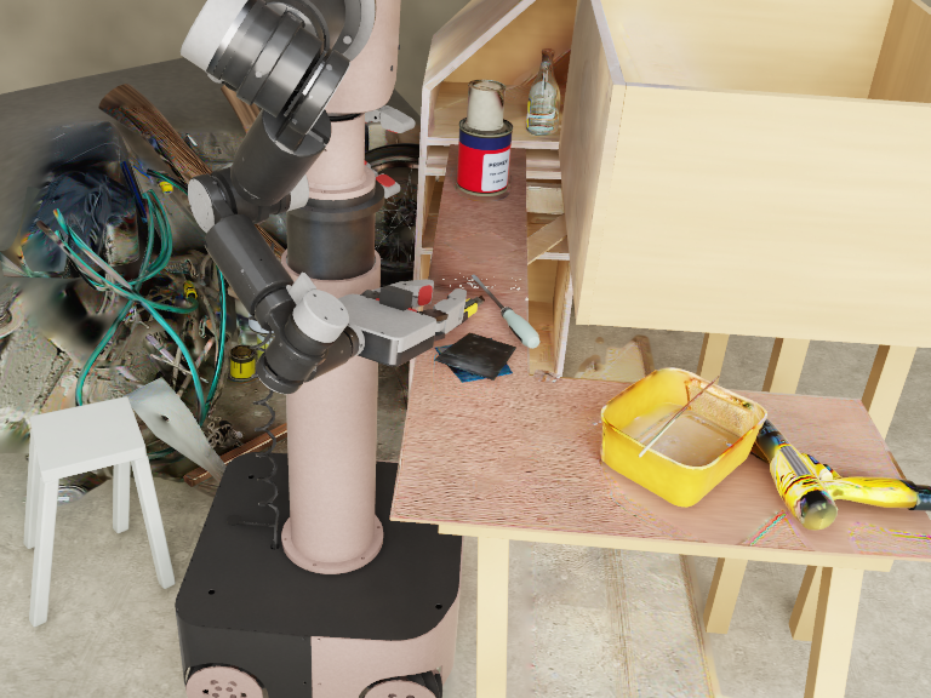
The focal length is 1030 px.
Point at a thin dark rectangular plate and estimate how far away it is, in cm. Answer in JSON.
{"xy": [493, 358], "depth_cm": 154.3}
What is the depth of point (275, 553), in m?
1.916
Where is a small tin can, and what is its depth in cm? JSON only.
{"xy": [490, 106], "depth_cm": 197.1}
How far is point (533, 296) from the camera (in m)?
3.001
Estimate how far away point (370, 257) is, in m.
1.614
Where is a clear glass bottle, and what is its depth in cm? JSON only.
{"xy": [544, 96], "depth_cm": 231.7}
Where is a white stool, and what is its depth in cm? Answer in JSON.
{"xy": [83, 428], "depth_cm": 203.1}
